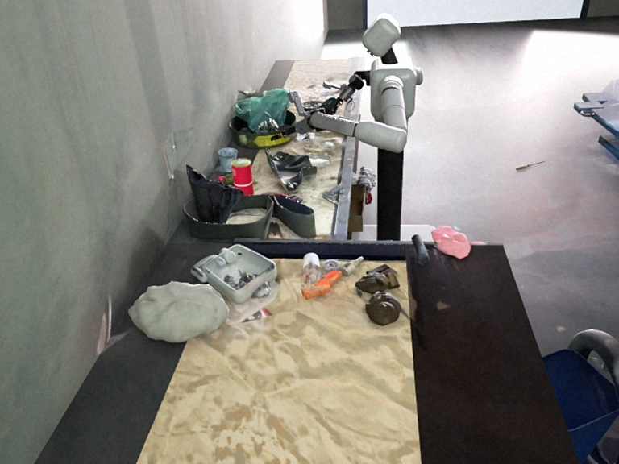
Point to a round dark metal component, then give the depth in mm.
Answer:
(383,303), 1533 mm

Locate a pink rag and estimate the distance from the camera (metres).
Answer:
(454, 246), 1.783 metres

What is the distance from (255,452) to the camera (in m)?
1.202

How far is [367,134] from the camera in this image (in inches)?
74.40

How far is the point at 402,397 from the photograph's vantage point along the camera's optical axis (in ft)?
4.273

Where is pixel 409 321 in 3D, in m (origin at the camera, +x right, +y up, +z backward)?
(0.307, -0.275, -1.527)

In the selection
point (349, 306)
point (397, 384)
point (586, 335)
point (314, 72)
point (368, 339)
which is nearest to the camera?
point (397, 384)

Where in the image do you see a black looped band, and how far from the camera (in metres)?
(303, 215), 1.905 metres

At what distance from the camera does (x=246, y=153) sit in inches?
105.17

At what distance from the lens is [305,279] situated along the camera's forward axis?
1.675m

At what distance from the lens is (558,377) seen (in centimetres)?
191.1

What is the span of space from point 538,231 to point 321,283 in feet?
7.038

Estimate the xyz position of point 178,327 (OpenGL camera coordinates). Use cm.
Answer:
(-38.3, -27.9, -145.8)

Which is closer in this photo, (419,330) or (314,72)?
(419,330)

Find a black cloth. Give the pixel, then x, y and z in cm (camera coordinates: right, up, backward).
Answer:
(221, 196), at (-36.2, 14.7, -204.5)

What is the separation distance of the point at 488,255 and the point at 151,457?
1.246 metres

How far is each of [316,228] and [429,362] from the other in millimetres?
793

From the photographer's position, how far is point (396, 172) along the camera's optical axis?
246.2cm

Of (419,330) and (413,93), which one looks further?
(413,93)

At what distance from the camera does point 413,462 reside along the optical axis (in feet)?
3.779

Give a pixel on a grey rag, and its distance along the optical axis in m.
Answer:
[169, 322], 1.451 m

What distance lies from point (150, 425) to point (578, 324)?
7.166ft

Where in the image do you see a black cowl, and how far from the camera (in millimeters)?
(294, 168), 2453 millimeters
